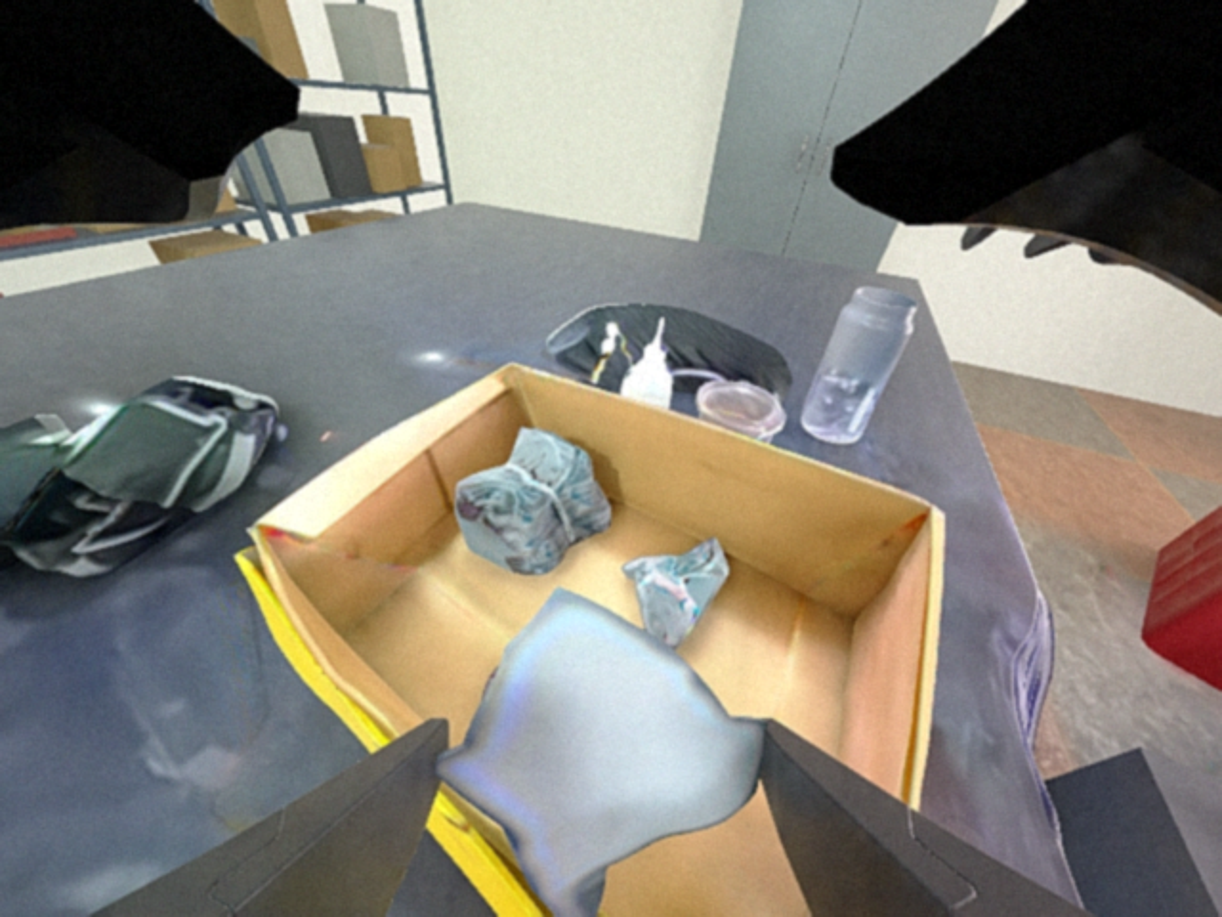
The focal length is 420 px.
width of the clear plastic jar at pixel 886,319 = 2.8in
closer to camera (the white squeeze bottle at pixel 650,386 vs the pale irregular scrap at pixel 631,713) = The pale irregular scrap
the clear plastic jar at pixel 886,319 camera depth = 16.5in
